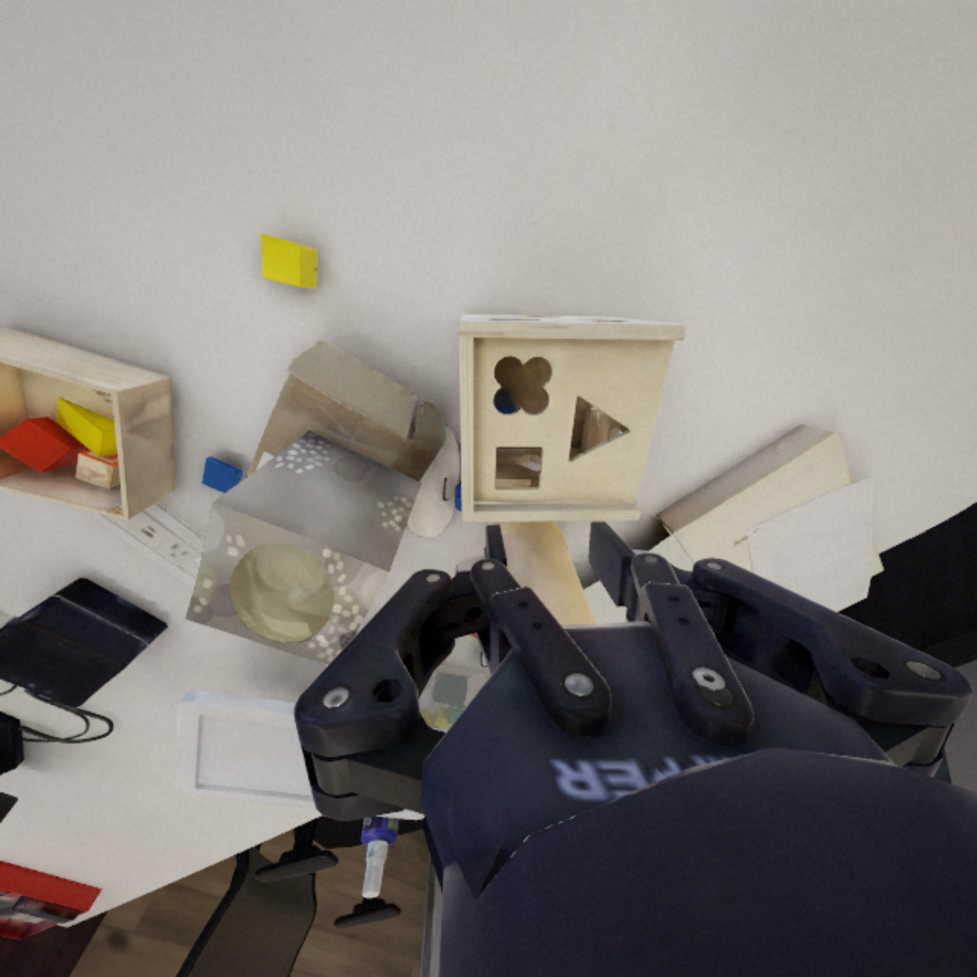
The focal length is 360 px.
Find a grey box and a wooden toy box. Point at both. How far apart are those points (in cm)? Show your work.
Grey box: at (321, 524), depth: about 23.8 cm
Wooden toy box: at (571, 420), depth: about 25.2 cm
Offset in the image plane: about 18.4 cm
Depth offset = 25.2 - 23.8 = 1.4 cm
Total distance = sqrt(offset in the image plane^2 + depth offset^2) = sqrt(18.4^2 + 1.4^2) = 18.5 cm
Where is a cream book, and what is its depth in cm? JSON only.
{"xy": [765, 480], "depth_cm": 38.3}
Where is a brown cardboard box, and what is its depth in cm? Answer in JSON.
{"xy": [374, 414], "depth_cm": 32.0}
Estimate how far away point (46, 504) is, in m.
0.40
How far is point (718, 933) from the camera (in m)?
0.03
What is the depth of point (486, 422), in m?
0.25
